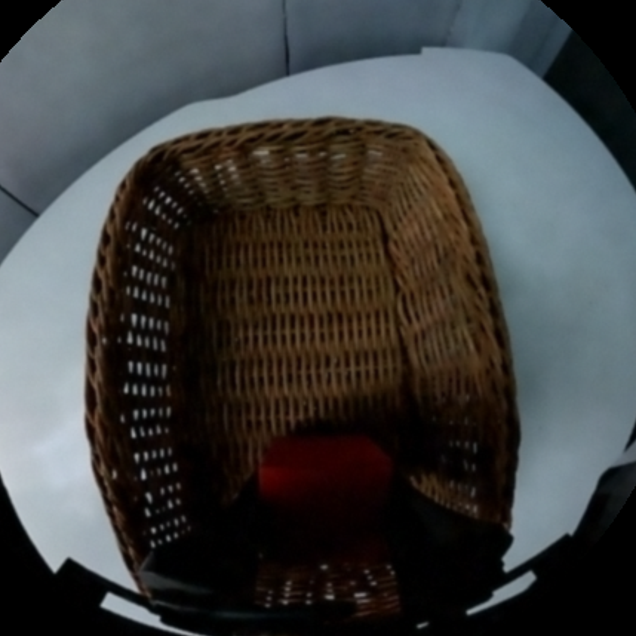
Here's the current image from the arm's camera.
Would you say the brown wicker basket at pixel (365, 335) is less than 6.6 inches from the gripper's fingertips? Yes.
